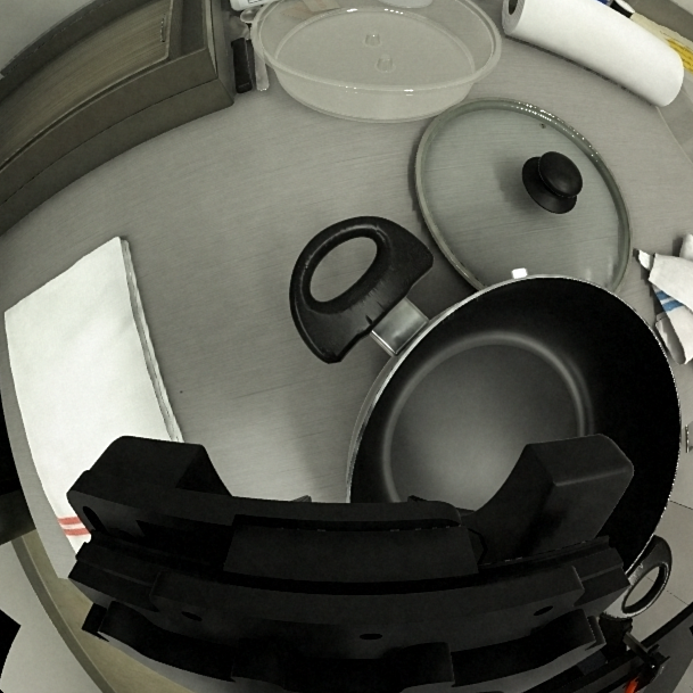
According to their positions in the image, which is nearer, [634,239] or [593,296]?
[593,296]

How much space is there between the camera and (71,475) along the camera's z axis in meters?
0.250

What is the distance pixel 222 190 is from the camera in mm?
280

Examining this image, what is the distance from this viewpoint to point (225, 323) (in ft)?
0.892

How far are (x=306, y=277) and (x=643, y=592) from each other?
1.948 m

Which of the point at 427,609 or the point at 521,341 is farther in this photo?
the point at 521,341

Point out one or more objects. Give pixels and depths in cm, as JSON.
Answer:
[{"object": "glass lid", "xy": [491, 209], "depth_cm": 24.6}, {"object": "paper towel roll", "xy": [545, 9], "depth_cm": 21.4}, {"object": "wooden tray", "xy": [82, 71], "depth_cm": 24.2}, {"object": "clear container", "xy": [308, 46], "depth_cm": 28.7}]

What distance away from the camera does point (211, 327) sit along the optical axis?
0.272 m

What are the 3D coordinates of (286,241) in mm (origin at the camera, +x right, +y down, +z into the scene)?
(-51, -88, 275)

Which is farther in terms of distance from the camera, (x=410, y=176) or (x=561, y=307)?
(x=410, y=176)

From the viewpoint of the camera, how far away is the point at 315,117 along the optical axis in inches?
11.12

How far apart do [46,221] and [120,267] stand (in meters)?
0.178

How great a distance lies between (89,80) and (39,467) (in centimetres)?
46.1

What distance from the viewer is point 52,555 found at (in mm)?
261

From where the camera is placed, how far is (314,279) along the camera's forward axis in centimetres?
27.2

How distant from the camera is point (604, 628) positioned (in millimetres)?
240

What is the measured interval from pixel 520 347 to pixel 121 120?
45.1cm

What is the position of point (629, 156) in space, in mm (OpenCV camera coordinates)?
(358, -240, 275)
